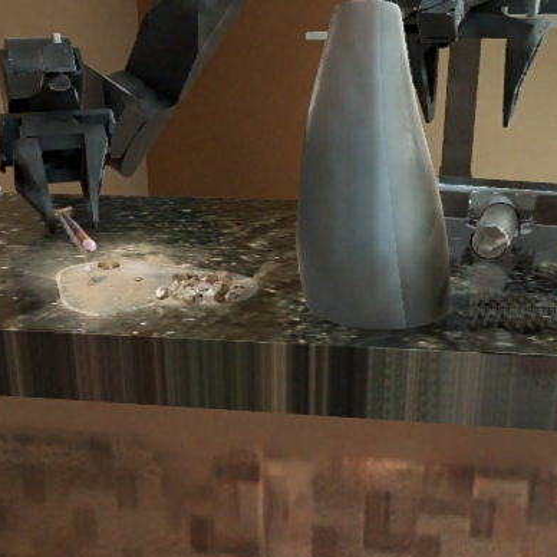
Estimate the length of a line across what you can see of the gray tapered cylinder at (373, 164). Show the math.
Actual size ≈ 8.1 cm
Opposite edges: (300, 170), (430, 160)
Apparent size = √((430 − 300)² + (170 − 160)²) = 130 px
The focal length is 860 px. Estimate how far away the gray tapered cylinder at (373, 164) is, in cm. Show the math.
Depth = focal length × actual size ÷ apparent size = 860 × 8.1 ÷ 130 = 53.6 cm
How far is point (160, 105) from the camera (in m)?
1.106
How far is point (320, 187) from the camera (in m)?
0.524
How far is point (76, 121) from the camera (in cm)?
75.9
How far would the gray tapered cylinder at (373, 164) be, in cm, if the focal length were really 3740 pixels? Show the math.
Depth = focal length × actual size ÷ apparent size = 3740 × 8.1 ÷ 130 = 233.0 cm
